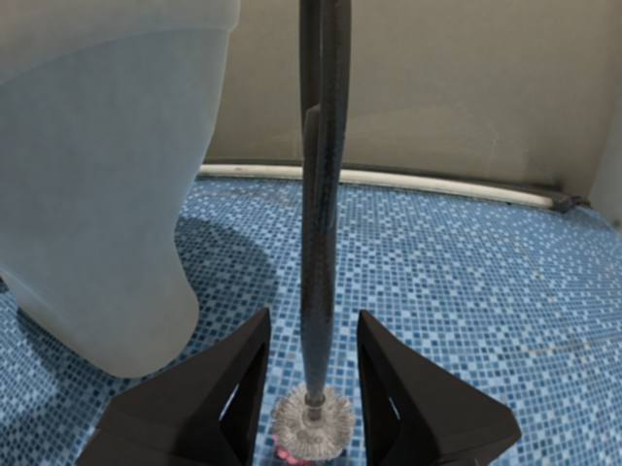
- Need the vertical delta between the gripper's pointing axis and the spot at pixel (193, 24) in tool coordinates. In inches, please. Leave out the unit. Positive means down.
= -5.3
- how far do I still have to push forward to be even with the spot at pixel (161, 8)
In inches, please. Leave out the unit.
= 1.1
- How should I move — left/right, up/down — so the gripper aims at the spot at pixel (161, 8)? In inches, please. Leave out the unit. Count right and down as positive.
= [-2.7, -5.4]
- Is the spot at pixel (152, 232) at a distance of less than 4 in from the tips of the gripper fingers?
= no
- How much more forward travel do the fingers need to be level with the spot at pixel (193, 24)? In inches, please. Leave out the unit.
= 2.1
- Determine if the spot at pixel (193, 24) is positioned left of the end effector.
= yes
